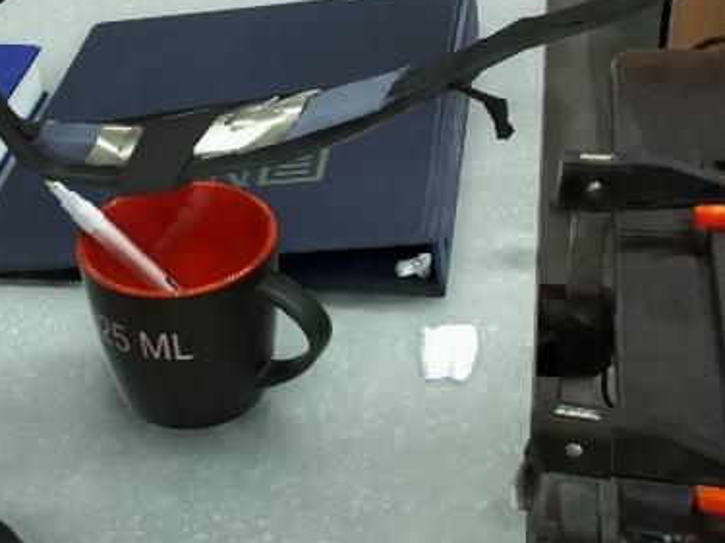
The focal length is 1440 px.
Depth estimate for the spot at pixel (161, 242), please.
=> approximately 26.8 in
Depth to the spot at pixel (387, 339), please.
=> approximately 27.9 in
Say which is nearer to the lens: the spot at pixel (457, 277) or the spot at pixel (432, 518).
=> the spot at pixel (432, 518)
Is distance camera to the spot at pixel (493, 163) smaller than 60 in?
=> yes
